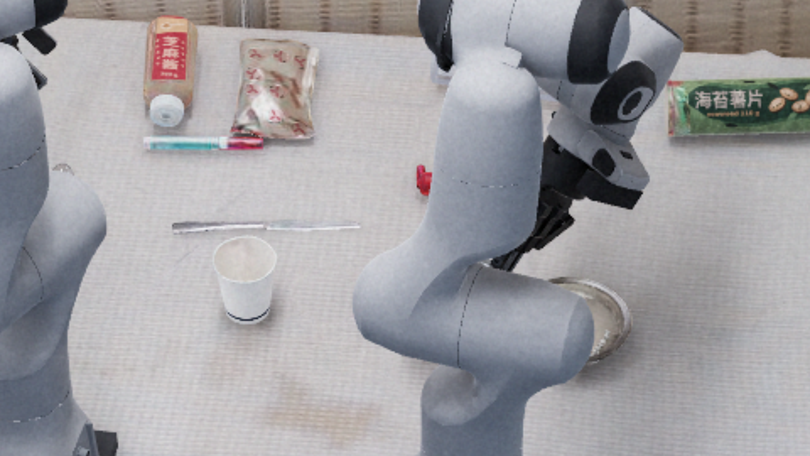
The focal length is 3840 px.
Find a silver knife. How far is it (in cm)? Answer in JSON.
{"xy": [201, 228], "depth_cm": 457.7}
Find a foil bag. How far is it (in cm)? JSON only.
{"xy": [269, 97], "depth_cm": 468.9}
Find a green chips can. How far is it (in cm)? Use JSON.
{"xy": [778, 112], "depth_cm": 464.4}
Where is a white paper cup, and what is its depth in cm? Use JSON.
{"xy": [245, 286], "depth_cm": 441.8}
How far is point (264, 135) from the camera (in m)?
4.67
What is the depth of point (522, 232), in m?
3.90
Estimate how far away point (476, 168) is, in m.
3.85
